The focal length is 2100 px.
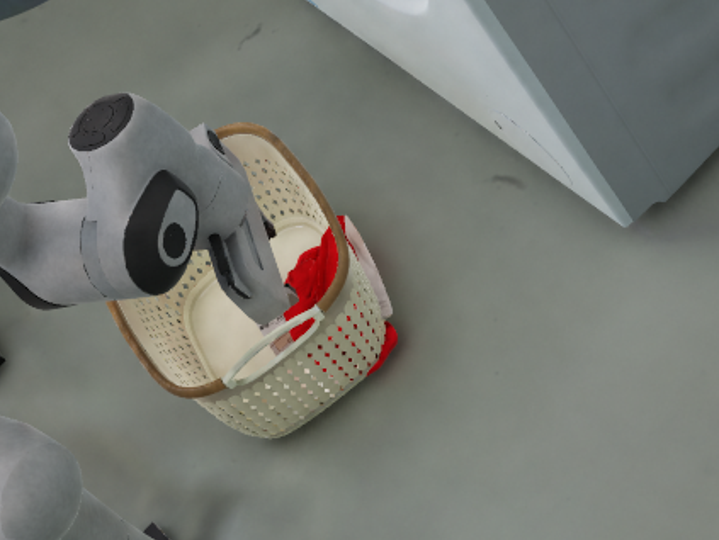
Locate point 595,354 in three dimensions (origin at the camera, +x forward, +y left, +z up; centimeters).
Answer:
(197.6, -22.2, -7.9)

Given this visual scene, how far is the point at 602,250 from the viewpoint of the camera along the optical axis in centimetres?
203.6

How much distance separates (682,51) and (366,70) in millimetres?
489

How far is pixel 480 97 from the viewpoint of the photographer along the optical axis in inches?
79.39

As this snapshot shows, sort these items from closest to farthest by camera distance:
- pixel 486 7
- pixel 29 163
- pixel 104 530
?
pixel 486 7 < pixel 104 530 < pixel 29 163

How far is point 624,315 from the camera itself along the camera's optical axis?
1985 mm

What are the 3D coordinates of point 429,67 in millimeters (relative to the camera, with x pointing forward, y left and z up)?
(2099, -69, 202)

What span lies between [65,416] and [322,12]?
21.44 inches

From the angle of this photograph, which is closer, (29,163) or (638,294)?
(638,294)

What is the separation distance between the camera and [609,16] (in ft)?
6.024

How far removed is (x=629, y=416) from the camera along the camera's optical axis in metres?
1.923

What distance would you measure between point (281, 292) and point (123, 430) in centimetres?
30.5

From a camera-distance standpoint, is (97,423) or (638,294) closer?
(638,294)

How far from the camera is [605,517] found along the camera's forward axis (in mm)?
1879

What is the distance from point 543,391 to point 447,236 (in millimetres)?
229

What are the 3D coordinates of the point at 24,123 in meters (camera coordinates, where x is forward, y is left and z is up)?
(2.528, 0.401, 0.176)

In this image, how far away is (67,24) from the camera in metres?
2.589

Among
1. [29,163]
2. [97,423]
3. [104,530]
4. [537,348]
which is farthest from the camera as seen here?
[29,163]

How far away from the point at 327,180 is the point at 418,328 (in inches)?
9.55

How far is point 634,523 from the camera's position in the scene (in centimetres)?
186.2

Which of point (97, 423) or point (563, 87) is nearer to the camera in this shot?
point (563, 87)

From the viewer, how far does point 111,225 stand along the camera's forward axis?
1853mm

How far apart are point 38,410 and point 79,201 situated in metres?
0.431
